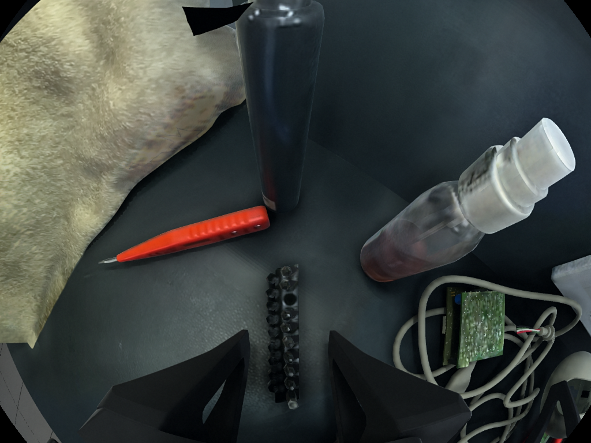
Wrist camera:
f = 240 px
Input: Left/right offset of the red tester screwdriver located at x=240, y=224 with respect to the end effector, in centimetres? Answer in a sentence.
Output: The arm's lateral step to align the jaws with the red tester screwdriver located at x=240, y=224 is 3.0 cm to the left.
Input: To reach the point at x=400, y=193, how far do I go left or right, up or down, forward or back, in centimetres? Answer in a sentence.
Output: My fingers reach the point at x=400, y=193 once I move 8.2 cm to the right, 6.6 cm up and 7.5 cm forward.
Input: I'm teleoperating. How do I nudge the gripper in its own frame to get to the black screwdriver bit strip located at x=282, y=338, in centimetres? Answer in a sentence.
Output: Move 0.4 cm to the left, 1.3 cm down and 1.8 cm forward.
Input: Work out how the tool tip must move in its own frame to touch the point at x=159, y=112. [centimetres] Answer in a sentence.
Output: The displacement from the fingertips to the point at x=159, y=112 in the end-effector frame is 8.0 cm to the left, 12.0 cm up and 3.6 cm forward.
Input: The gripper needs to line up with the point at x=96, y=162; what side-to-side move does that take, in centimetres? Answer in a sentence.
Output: Measured sideways from the fingers, the position of the point at x=96, y=162 is 13.4 cm to the left.
